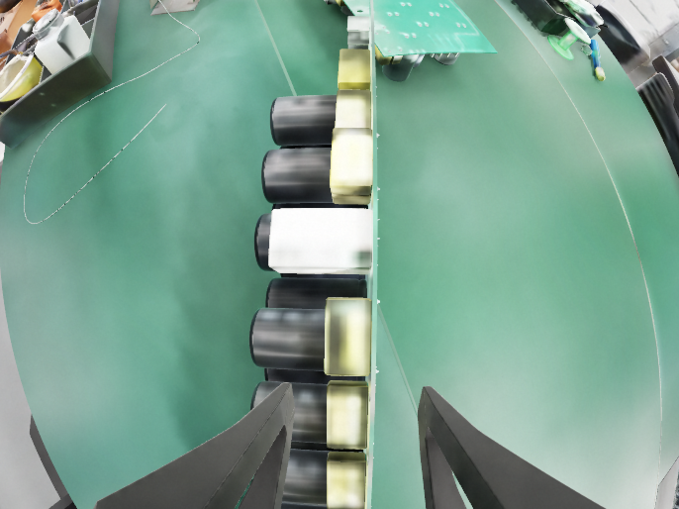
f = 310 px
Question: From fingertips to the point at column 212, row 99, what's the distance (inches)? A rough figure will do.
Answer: 14 inches

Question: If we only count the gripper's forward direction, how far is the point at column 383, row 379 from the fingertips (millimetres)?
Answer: 152 millimetres

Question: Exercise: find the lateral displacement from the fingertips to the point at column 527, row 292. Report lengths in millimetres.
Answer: 200 millimetres to the right

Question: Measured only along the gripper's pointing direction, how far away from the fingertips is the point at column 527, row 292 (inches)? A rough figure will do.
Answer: 9 inches

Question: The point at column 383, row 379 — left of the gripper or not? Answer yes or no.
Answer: no

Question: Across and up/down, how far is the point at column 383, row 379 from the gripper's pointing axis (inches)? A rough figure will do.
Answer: 1 inch to the right; 5 inches down

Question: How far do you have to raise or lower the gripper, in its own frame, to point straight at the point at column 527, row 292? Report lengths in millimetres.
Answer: 67 millimetres down

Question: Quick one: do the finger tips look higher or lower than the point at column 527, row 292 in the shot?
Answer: lower

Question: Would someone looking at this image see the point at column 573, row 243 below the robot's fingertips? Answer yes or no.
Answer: no

